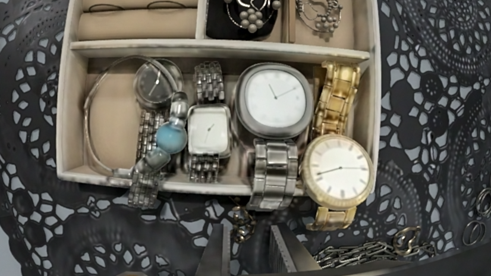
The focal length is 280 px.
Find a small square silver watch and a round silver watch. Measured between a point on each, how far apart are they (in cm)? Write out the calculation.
Small square silver watch: pixel (218, 134), depth ≈ 13.0 cm
Round silver watch: pixel (263, 90), depth ≈ 12.9 cm
Offset in the image plane ≈ 2.9 cm
Depth offset = 13.0 − 12.9 = 0.1 cm
Total distance = √(offset in the image plane² + depth offset²) = √(2.9² + 0.1²) = 2.9 cm
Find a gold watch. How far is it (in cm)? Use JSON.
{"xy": [333, 165], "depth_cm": 11.7}
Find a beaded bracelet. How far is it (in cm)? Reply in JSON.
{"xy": [166, 139], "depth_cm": 11.5}
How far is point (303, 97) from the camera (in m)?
0.128
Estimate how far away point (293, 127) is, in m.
0.124
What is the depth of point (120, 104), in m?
0.143
